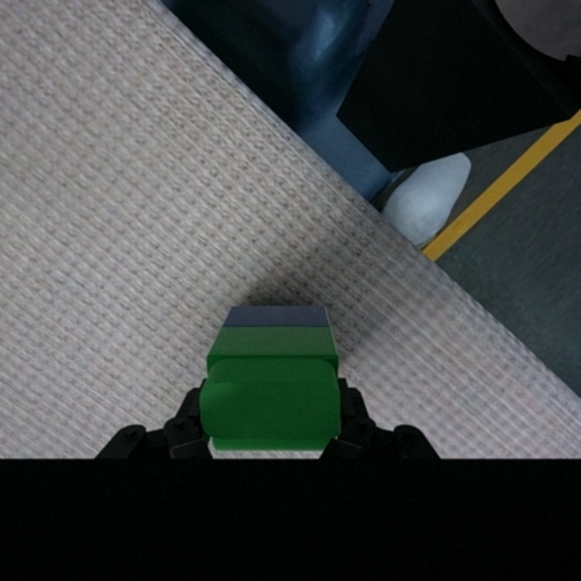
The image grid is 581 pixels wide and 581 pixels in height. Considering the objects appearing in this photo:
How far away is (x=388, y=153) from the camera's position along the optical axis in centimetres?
58.1

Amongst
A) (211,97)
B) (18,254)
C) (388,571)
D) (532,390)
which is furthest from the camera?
(532,390)

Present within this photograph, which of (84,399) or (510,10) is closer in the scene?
(510,10)

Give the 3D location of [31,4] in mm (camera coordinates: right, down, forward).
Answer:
(-154, -170, 220)

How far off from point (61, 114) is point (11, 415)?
0.224 meters

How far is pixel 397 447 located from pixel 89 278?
22.7cm

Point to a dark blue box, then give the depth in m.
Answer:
(291, 319), 0.222 m

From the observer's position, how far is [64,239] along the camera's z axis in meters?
0.254

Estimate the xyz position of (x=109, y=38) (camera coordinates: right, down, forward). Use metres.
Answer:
(-0.109, -0.152, 0.224)

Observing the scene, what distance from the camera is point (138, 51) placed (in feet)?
0.738

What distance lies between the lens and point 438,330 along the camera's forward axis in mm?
266

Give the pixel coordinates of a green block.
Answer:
[256, 408]

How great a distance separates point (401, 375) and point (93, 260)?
23.6 cm

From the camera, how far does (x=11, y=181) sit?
0.245m

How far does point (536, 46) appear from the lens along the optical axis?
8.55 inches

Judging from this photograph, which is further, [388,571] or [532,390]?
[532,390]

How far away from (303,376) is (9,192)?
9.28 inches

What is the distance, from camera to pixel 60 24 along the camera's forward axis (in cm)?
22.2

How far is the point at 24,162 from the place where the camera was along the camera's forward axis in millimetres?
242
